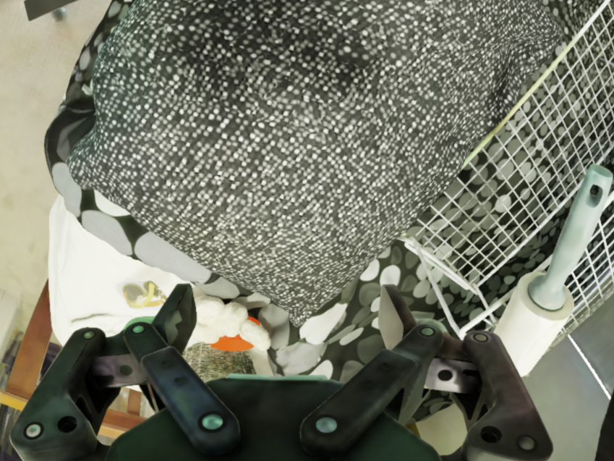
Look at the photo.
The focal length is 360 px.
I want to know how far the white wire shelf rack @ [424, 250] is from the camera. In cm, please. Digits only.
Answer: 51.1
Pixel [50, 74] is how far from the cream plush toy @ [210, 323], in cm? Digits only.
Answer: 110.4
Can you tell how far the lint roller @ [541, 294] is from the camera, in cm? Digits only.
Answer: 27.6
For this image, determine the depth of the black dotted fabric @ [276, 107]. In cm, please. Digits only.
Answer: 33.1
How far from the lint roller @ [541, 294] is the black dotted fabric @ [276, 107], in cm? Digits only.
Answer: 30.0
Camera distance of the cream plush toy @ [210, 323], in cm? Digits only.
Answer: 65.9
